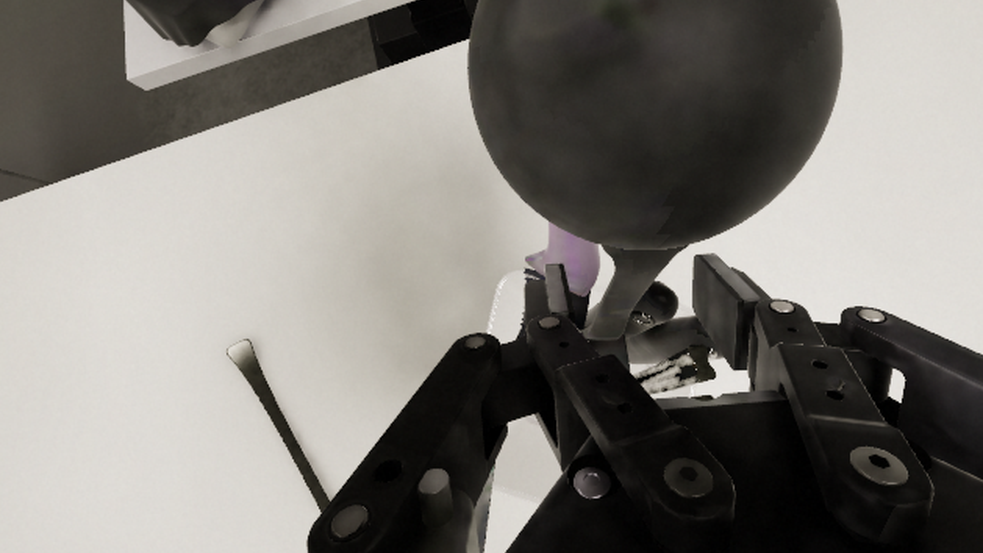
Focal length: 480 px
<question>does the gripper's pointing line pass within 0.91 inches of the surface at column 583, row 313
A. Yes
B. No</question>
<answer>B</answer>
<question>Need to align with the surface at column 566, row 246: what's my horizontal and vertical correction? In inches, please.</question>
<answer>0.7 inches left; 0.0 inches up</answer>
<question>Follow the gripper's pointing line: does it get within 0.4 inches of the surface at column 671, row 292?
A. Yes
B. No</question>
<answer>B</answer>
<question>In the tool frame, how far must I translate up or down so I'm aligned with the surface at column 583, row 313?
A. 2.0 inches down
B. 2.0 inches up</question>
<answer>A</answer>
